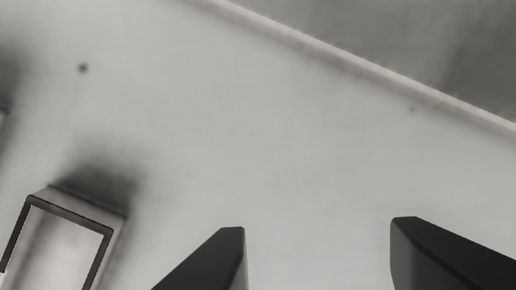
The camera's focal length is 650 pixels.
Input: What's the depth to the point at (214, 158)? Answer in cm. Digits only.
Output: 14.0
Input: Gripper needs to go left or right to reach the point at (214, 158)?
Output: left
